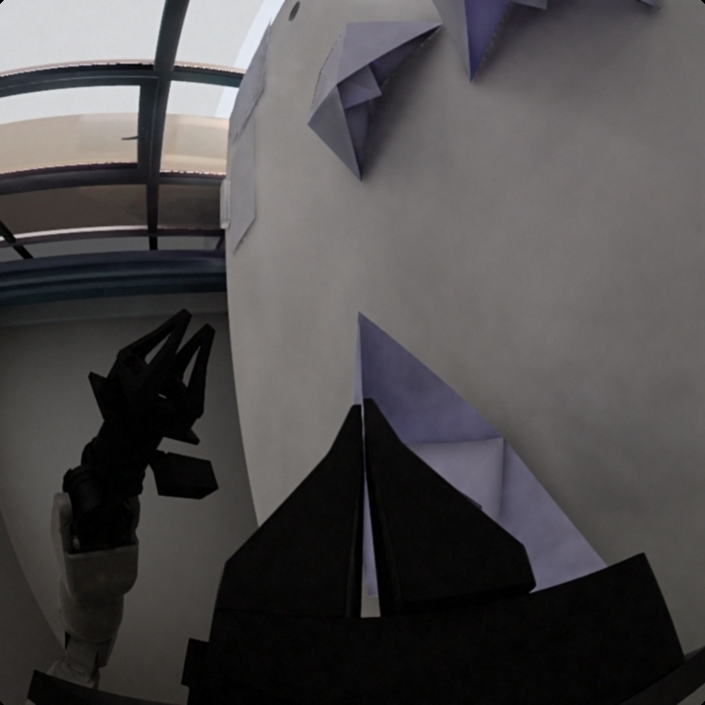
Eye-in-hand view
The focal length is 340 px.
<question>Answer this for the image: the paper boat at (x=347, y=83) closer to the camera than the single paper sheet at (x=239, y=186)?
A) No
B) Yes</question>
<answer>B)</answer>
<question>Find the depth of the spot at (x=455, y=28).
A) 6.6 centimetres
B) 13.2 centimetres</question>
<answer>B)</answer>
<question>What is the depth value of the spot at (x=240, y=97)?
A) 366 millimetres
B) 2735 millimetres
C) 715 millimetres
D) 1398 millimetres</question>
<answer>C)</answer>
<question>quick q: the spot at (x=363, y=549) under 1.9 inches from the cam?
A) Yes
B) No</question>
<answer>B)</answer>
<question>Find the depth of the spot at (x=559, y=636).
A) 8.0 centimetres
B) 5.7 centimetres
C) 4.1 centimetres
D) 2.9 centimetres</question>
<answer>D)</answer>
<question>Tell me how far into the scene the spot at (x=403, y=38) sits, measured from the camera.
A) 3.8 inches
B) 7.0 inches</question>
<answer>B)</answer>
